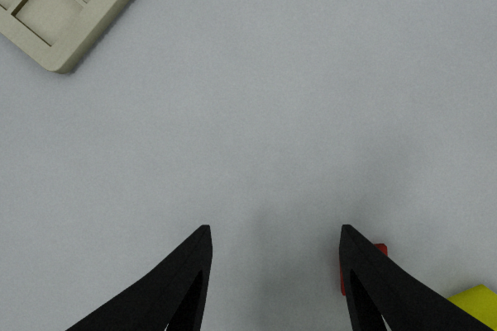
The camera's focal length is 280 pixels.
Is pixel column 7, row 149 less than 9.3 inches from where the fingers end? Answer: Yes.
